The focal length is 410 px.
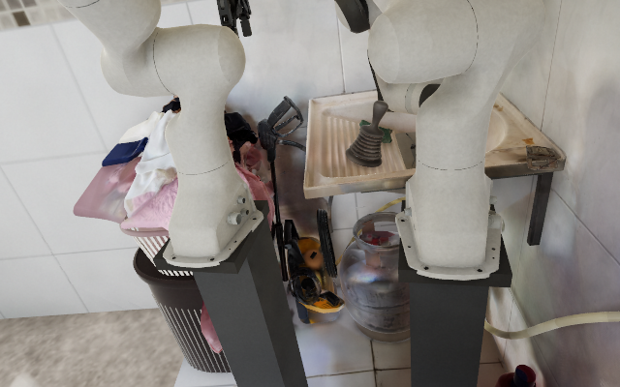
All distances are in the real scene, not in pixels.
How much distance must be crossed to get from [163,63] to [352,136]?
0.742m

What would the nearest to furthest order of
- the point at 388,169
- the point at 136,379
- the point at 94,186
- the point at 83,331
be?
1. the point at 388,169
2. the point at 94,186
3. the point at 136,379
4. the point at 83,331

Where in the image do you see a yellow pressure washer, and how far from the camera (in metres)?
(305, 253), 1.631 metres

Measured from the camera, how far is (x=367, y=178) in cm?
98.0

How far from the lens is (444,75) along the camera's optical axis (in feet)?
1.899

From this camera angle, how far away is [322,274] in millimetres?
1624

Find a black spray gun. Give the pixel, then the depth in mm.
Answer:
(266, 131), 1426 mm

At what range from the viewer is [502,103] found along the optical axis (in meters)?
1.190

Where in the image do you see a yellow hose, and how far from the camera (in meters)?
(548, 326), 0.777 meters

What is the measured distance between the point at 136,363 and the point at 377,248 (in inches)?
47.43

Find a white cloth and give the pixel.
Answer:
(163,163)

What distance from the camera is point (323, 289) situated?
164.7 centimetres

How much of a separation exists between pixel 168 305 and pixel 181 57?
3.450 feet

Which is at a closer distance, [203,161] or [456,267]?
[456,267]

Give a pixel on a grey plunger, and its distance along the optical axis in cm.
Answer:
(368, 151), 113.4 cm

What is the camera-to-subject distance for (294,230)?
5.554 ft

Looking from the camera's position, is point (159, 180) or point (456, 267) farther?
point (159, 180)

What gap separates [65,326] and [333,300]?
140.5cm

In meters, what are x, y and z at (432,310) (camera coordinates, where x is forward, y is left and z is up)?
(0.798, -0.240, -0.228)

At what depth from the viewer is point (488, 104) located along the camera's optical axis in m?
0.596

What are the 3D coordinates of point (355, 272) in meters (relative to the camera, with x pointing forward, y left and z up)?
(1.487, -0.164, -0.287)

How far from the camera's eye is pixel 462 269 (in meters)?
0.640
